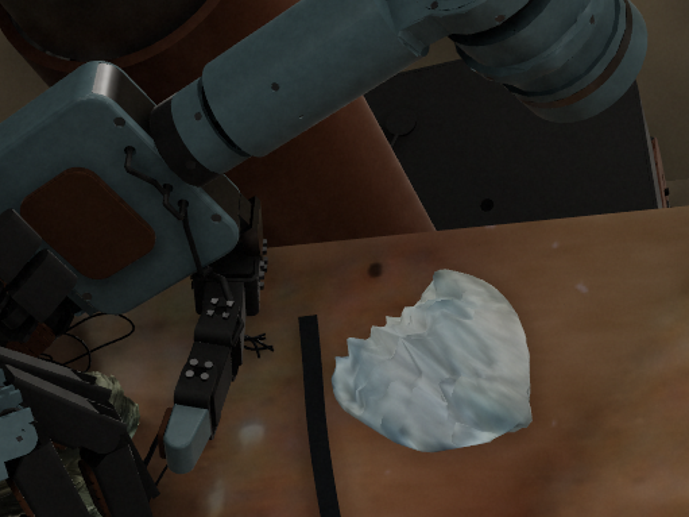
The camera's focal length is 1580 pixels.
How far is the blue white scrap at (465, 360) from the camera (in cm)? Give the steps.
True size ≈ 8.7 cm
Endpoints: (375, 430), (518, 320)
Size in pixels = √((518 - 375)² + (430 - 320)²) = 180 px
Depth = focal length · true size / size in pixels = 1580 · 8.7 / 180 = 76.4 cm
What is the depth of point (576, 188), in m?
1.352
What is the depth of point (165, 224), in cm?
73.8
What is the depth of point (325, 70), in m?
0.660
